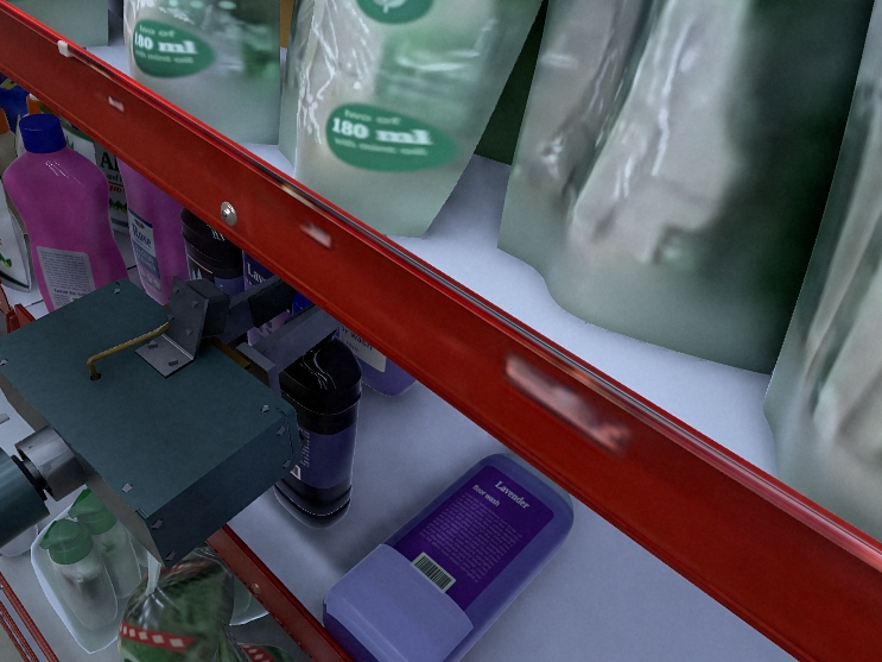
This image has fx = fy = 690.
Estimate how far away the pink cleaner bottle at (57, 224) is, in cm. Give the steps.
Actual size ≈ 7.2 cm
Endpoints: (28, 234), (107, 208)
Apparent size = √((107 - 28)² + (234 - 208)²) = 83 px
Distance from the camera = focal length · actual size / apparent size = 690 · 7.2 / 83 = 59.9 cm
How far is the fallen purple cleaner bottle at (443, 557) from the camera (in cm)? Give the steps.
Actual size ≈ 9.0 cm
Endpoints: (410, 519), (497, 618)
Apparent size = √((497 - 410)² + (618 - 519)²) = 132 px
Distance from the camera = focal length · actual size / apparent size = 690 · 9.0 / 132 = 47.0 cm
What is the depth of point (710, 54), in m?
0.19
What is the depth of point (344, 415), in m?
0.46
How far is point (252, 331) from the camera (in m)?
0.60
